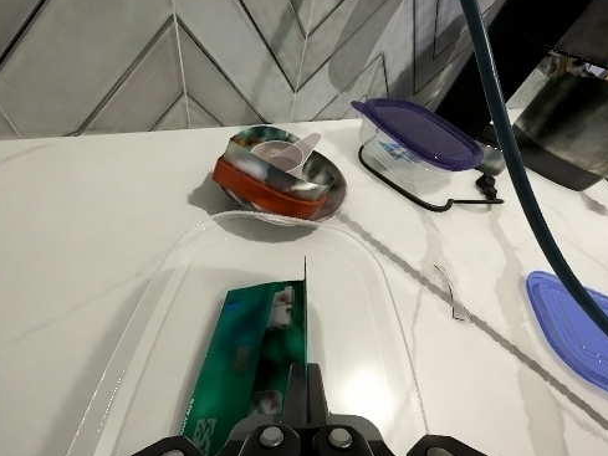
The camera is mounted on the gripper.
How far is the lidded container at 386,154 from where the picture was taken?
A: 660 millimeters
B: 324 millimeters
B
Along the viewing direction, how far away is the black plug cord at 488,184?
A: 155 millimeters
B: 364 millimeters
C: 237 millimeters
B
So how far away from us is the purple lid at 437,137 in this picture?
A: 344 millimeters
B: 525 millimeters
A
